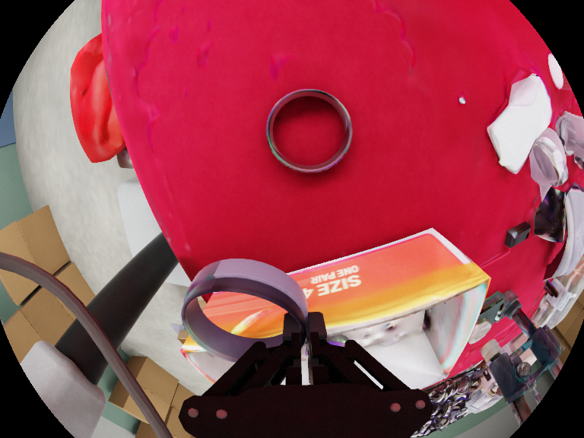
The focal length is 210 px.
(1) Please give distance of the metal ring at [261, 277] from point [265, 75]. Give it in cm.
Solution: around 16.9 centimetres
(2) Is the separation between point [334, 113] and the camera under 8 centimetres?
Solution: no
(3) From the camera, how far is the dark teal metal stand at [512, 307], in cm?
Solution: around 23.5 centimetres
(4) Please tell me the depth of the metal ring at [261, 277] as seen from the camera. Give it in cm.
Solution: around 9.6 centimetres
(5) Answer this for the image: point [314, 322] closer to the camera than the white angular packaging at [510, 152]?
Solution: yes
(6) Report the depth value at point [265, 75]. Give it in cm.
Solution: around 16.0 centimetres
